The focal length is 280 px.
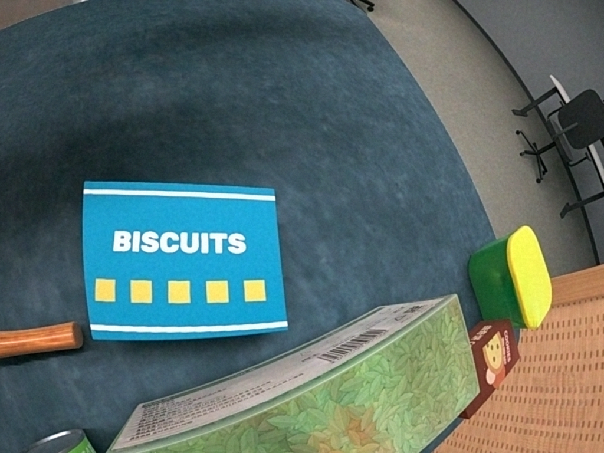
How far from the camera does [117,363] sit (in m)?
0.171

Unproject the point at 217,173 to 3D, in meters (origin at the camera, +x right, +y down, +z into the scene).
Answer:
(-0.077, -0.049, 0.251)

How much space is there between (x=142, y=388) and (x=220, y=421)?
0.350 feet

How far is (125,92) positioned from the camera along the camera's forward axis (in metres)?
0.236

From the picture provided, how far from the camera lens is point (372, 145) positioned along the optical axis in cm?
33.6

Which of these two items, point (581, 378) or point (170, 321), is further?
point (581, 378)

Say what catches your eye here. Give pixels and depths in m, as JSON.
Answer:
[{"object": "green container", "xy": [487, 285], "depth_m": 0.308}, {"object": "blue snack box", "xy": [192, 267], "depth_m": 0.169}]

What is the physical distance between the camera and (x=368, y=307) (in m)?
0.267

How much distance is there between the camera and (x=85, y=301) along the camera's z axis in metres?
0.175

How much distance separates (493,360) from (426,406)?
17.0 cm

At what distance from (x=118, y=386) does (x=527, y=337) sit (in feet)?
2.306

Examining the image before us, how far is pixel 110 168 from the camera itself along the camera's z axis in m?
0.212

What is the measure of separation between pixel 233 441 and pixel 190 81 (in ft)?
1.058

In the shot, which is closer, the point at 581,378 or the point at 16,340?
the point at 16,340

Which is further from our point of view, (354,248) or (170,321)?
(354,248)

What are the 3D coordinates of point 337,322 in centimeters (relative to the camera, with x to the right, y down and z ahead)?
(3.3, 8.8, 25.0)

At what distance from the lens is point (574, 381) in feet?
0.976

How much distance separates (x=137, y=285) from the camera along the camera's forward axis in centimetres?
15.2
